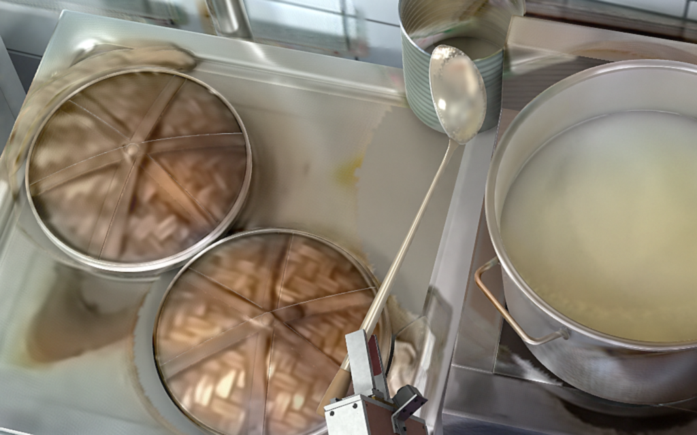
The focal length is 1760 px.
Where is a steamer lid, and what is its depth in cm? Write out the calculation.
Pixel: (166, 179)
Edges: (30, 206), (246, 134)
Span in the image = sqrt((246 - 30)^2 + (206 - 134)^2) = 228 px
Physical span: about 29.1 cm
Depth = focal length * physical span / span in the image = 1760 * 29.1 / 228 = 224.6 cm
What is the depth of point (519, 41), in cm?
211.5
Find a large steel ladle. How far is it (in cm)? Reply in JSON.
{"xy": [462, 100], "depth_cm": 185.7}
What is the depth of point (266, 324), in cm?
210.2
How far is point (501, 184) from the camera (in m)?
1.981
